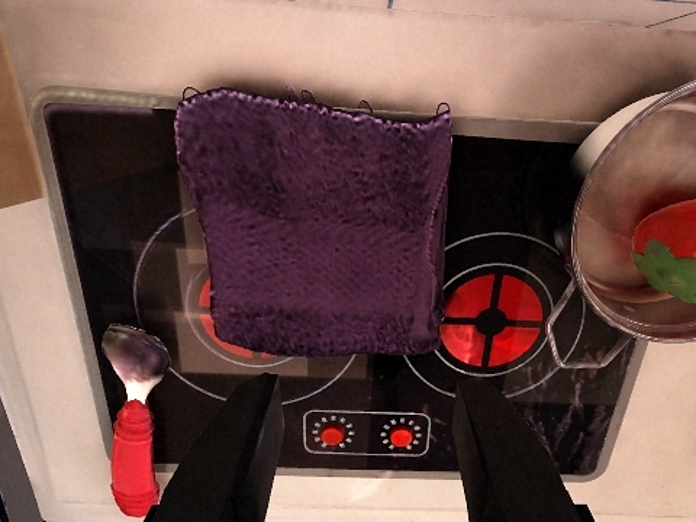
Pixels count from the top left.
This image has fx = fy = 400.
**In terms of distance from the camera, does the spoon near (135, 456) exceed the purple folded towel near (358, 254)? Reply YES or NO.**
YES

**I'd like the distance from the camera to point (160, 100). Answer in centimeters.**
about 16.4 centimeters

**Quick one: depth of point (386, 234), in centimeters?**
about 16.5 centimeters

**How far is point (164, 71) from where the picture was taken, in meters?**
about 0.164 meters

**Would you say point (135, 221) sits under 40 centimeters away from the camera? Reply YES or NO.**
YES

